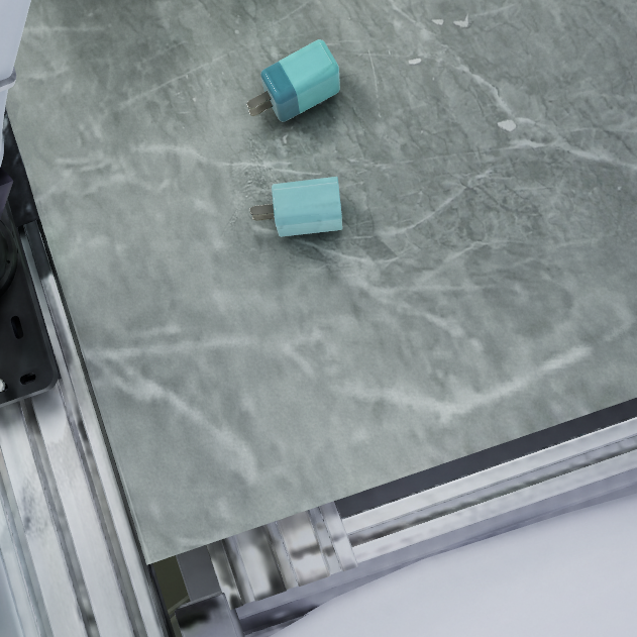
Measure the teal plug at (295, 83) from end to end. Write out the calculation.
Real size ≈ 6.3 cm
Edges: (249, 109), (335, 61)
Size in the image = √((335 − 249)² + (109 − 61)²) = 98 px
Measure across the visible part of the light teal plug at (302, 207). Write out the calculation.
Real size ≈ 5.9 cm
Edges: (250, 213), (340, 203)
Size in the image = √((340 − 250)² + (213 − 203)²) = 91 px
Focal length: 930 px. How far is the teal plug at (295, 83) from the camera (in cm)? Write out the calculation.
Distance from the camera = focal length × real size / size in the image = 930 × 6.3 / 98 = 59.8 cm
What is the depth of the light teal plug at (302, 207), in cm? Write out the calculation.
Distance from the camera = focal length × real size / size in the image = 930 × 5.9 / 91 = 60.3 cm
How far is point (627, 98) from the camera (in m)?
0.602
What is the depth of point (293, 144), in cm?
63.4
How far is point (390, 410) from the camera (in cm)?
59.5
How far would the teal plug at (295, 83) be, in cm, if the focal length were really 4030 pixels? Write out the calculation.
Distance from the camera = focal length × real size / size in the image = 4030 × 6.3 / 98 = 259.1 cm
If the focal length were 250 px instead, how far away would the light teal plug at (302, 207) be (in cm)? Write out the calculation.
Distance from the camera = focal length × real size / size in the image = 250 × 5.9 / 91 = 16.2 cm
